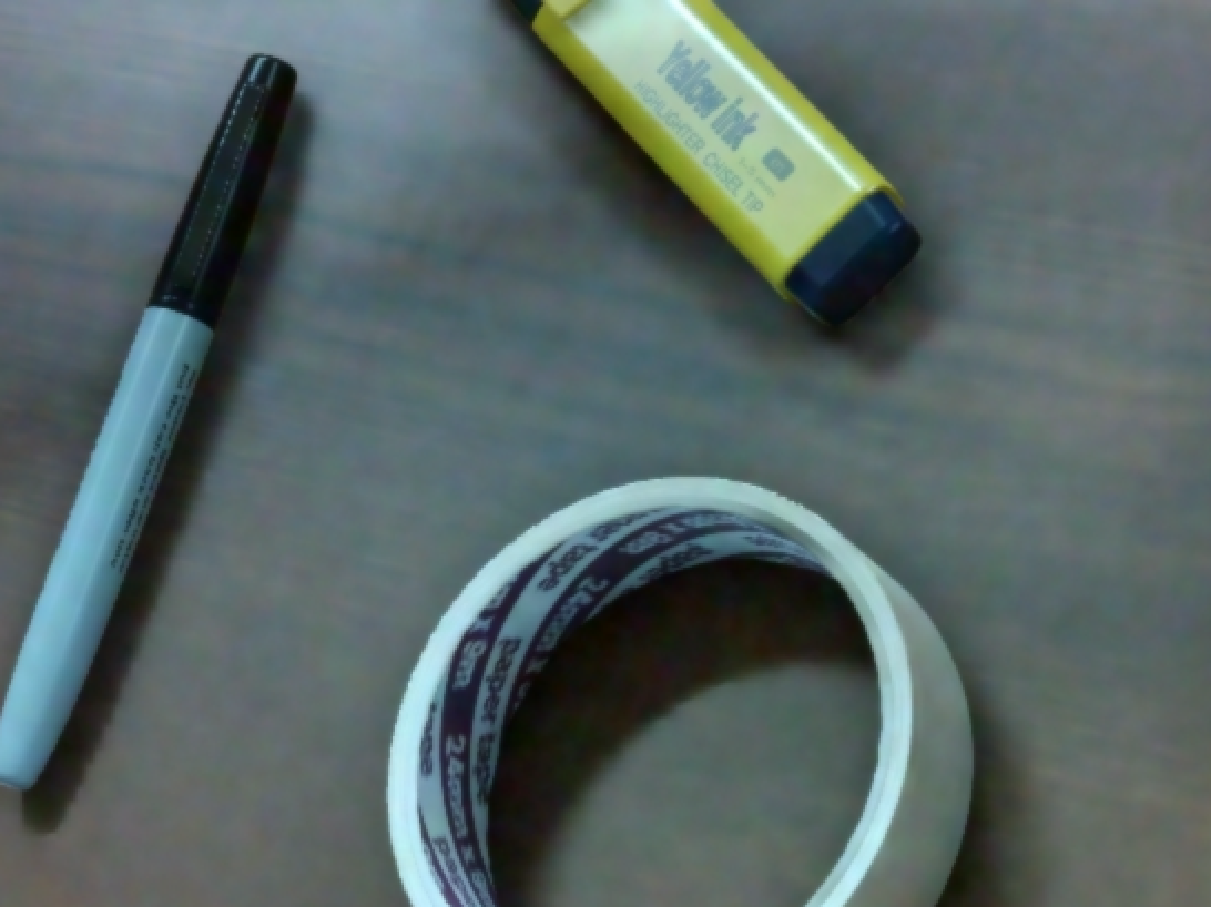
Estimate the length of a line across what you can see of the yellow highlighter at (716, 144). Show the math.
Real size ≈ 2.5 cm
Edge pixels: (676, 183), (785, 77)
Apparent size = √((785 - 676)² + (183 - 77)²) = 152 px
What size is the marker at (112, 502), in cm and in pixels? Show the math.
Real size ≈ 8.7 cm
Edge pixels: (7, 786), (182, 315)
Apparent size = √((182 - 7)² + (786 - 315)²) = 502 px
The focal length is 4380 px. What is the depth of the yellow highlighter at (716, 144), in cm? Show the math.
Distance from the camera = focal length × real size / apparent size = 4380 × 2.5 / 152 = 72.0 cm
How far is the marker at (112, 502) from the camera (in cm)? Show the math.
Distance from the camera = focal length × real size / apparent size = 4380 × 8.7 / 502 = 75.9 cm
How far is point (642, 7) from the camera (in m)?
0.735
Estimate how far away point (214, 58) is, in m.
0.790
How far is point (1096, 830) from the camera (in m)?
0.665
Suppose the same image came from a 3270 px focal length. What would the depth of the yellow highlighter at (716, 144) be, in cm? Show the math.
Distance from the camera = focal length × real size / apparent size = 3270 × 2.5 / 152 = 53.8 cm
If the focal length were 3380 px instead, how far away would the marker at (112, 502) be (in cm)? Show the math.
Distance from the camera = focal length × real size / apparent size = 3380 × 8.7 / 502 = 58.6 cm
